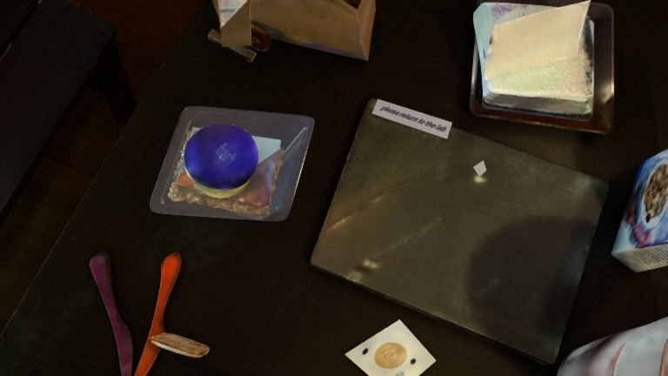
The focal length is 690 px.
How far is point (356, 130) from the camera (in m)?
1.06
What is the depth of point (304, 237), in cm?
100.6
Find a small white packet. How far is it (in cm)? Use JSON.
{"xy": [396, 346], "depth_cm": 97.8}
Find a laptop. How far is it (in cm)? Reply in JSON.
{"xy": [418, 251], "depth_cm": 100.0}
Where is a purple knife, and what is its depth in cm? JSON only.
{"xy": [103, 265], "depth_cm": 95.0}
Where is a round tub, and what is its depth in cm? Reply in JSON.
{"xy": [221, 157], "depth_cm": 89.0}
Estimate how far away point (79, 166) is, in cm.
174.4
